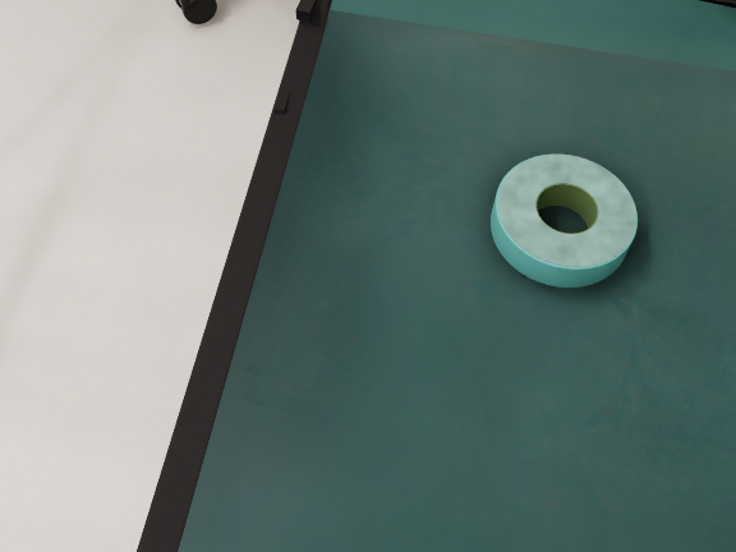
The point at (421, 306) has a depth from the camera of 11.8 in.
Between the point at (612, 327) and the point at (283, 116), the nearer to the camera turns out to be the point at (612, 327).
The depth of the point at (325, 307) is 11.7 in.
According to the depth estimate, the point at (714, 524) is 10.3 in from the camera.
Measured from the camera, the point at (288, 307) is 11.7 in away.
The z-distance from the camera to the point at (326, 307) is 11.7 in.
